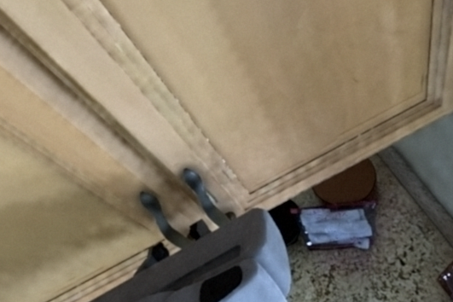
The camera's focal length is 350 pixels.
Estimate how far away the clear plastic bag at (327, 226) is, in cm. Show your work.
True size ≈ 18.0 cm
Opposite edges: (299, 229), (375, 223)
Size in pixels = √((375 - 299)² + (229 - 223)²) = 76 px
Distance from the camera = focal length · true size / size in pixels = 350 · 18.0 / 76 = 82.9 cm
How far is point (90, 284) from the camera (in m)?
0.431
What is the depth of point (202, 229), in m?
0.345
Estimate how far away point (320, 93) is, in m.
0.349
